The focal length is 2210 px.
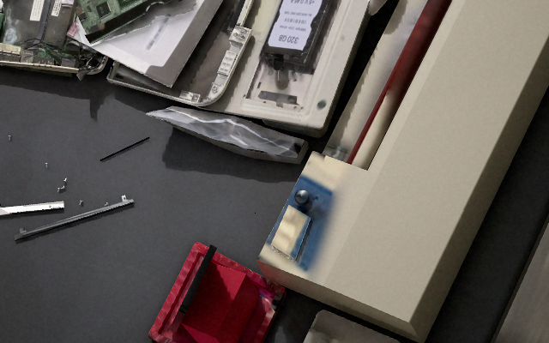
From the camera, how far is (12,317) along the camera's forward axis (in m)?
2.477

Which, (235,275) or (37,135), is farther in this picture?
(37,135)

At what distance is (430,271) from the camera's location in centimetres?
231.2

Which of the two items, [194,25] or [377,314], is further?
[194,25]

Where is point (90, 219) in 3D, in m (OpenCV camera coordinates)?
(-0.207, 0.055, 2.497)

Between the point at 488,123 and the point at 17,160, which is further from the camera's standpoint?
the point at 17,160

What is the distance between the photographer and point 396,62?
95.09 inches

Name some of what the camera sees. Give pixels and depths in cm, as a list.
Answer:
- black phone [195,281]: 227.9 cm
- flat rectangular panel [164,45]: 251.0 cm
- long metal bracket [20,236]: 250.4 cm
- crumpled plastic bag [217,130]: 247.4 cm
- long silver bracket [28,207]: 251.3 cm
- hard drive [299,15]: 247.3 cm

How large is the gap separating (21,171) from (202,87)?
231mm

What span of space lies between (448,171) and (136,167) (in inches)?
14.86

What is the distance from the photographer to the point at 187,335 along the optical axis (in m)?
2.429

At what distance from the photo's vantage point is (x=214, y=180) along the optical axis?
2.485 m

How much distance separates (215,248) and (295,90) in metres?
0.249

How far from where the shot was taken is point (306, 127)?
96.54 inches

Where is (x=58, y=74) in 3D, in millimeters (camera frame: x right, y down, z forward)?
(-248, -112, 2550)

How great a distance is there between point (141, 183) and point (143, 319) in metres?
0.158

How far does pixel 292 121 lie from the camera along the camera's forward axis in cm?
243.1

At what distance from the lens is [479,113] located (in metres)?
2.357
